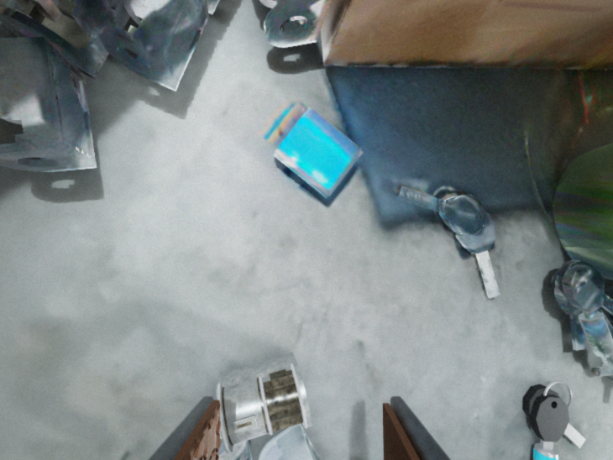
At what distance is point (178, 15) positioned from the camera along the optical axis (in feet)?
0.442

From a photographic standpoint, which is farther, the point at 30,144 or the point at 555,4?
the point at 555,4

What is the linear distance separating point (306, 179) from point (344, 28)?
0.226 ft

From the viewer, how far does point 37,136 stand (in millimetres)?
124

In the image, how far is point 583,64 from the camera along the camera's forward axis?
0.201 metres

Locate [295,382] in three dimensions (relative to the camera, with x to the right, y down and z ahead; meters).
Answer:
(-0.005, 0.066, 0.143)

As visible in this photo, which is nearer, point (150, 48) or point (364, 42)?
point (150, 48)

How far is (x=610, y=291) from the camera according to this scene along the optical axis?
0.199m

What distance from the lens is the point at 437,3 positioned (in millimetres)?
136

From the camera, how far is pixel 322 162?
0.163 m

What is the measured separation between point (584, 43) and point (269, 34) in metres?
0.167

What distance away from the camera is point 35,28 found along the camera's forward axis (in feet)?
0.420

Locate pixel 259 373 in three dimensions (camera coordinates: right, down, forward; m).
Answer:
(-0.022, 0.065, 0.152)

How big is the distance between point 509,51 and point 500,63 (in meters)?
0.013

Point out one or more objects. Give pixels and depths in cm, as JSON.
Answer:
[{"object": "keys", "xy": [476, 228], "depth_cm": 18.3}, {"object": "grey metal bracket", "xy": [29, 70], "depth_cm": 12.4}]

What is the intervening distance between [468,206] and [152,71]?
0.566 ft

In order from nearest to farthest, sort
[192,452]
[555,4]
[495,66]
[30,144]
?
1. [192,452]
2. [30,144]
3. [555,4]
4. [495,66]

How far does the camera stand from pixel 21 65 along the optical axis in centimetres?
12.4
